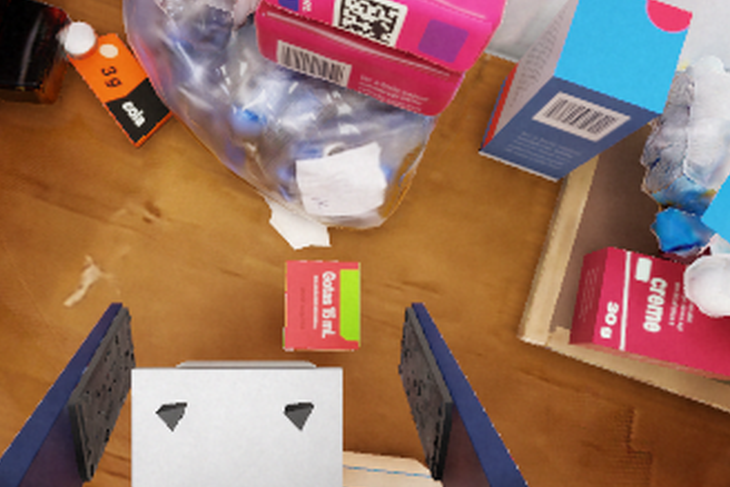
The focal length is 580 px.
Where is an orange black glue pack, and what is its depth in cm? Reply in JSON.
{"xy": [134, 103], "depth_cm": 35.1}
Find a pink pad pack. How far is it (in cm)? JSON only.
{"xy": [317, 54], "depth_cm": 24.8}
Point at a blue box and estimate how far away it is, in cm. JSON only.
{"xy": [570, 81], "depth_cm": 25.7}
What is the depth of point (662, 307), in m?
0.308
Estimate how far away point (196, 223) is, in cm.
35.1
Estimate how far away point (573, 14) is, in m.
0.262
